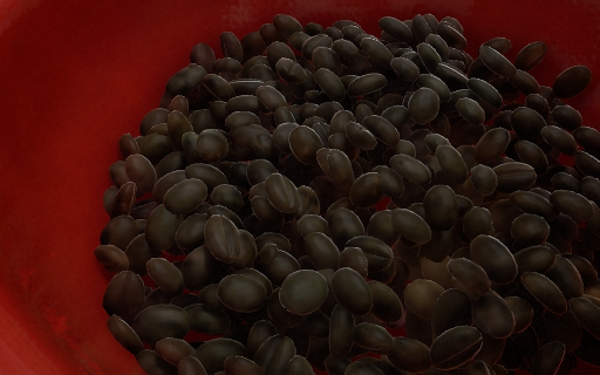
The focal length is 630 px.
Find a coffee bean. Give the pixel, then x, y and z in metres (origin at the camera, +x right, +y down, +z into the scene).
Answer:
(246, 134), at (-0.012, -0.012, 0.145)

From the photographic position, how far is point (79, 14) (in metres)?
0.14

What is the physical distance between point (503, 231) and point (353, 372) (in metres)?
0.05

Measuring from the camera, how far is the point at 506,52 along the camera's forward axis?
174 mm

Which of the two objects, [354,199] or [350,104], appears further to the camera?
[350,104]

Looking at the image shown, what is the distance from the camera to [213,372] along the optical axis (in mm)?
113

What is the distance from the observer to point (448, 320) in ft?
0.37

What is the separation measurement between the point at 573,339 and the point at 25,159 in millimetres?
111

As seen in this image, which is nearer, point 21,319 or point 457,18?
point 21,319

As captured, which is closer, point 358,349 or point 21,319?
point 21,319

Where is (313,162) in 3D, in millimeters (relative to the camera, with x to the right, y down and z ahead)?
(3, -6, 138)

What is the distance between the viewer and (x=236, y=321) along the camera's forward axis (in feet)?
0.42

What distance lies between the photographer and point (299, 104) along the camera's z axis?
6.46 inches

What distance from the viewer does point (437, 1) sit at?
177 millimetres

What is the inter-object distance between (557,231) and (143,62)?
104 mm

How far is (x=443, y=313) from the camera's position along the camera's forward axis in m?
0.11

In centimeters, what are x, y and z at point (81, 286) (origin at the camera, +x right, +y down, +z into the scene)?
(-4.0, 1.8, 11.4)

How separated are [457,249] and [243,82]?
67 mm
